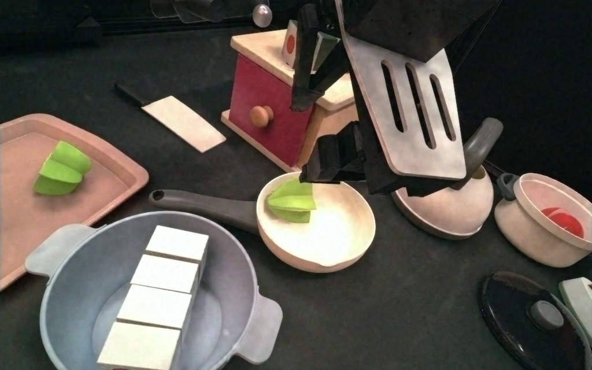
viewer distance to the surface at column 93, row 23 (cm): 46
the cleaver at column 206, row 138 range from camera (cm): 39
est. distance the surface at column 256, row 19 to the surface at column 93, row 23 (cm): 49
camera range to the green toy at column 60, row 162 (cm): 27
the surface at column 418, row 88-to-black disc at column 528, row 309 depth gap (cm): 17
